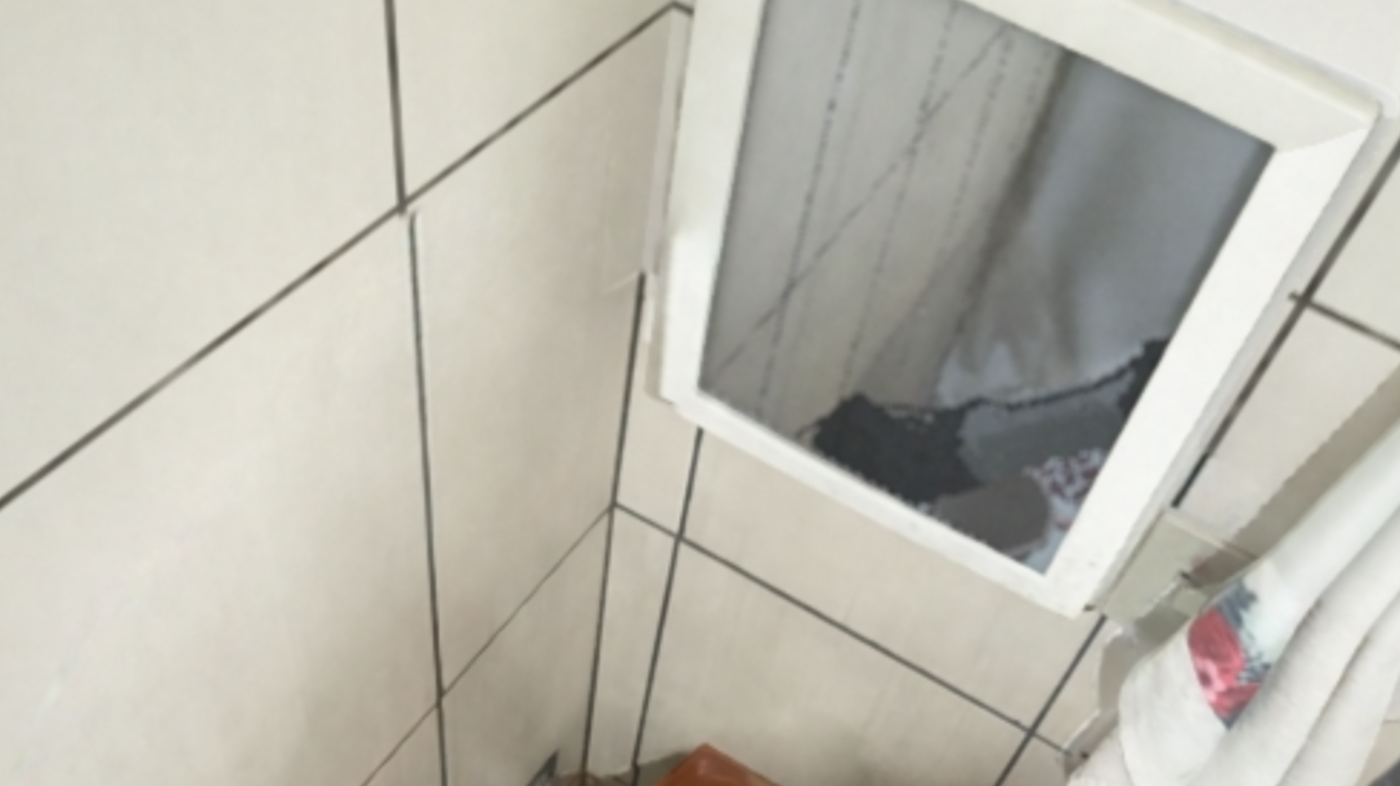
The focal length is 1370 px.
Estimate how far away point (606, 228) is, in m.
0.833
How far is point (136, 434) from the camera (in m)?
0.529
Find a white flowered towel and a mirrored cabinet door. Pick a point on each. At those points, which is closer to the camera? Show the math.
White flowered towel: pixel (1318, 669), depth: about 75.8 cm
Mirrored cabinet door: pixel (1097, 185), depth: about 57.7 cm
Compare the depths: 57.7 < 75.8
Closer to the camera: mirrored cabinet door
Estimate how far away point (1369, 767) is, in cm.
89.6
